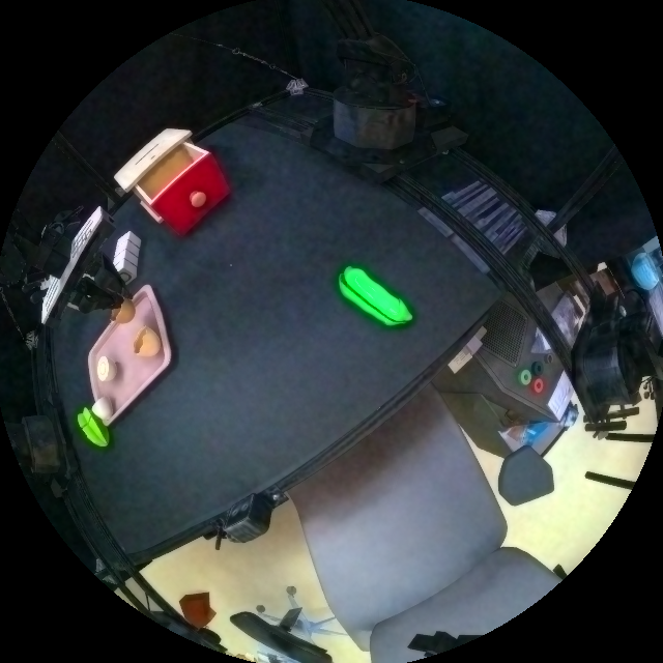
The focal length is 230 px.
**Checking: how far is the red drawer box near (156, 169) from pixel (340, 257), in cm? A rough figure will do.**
approximately 37 cm

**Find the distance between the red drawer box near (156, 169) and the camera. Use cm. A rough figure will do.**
approximately 25 cm

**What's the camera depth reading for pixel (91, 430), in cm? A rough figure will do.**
approximately 21 cm

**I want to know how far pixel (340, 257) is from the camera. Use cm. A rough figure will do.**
approximately 27 cm

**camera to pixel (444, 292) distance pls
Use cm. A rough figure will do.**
approximately 25 cm

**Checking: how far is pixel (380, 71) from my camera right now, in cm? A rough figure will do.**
approximately 16 cm

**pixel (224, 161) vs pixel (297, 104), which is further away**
pixel (297, 104)

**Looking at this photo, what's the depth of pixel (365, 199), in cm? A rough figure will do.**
approximately 29 cm

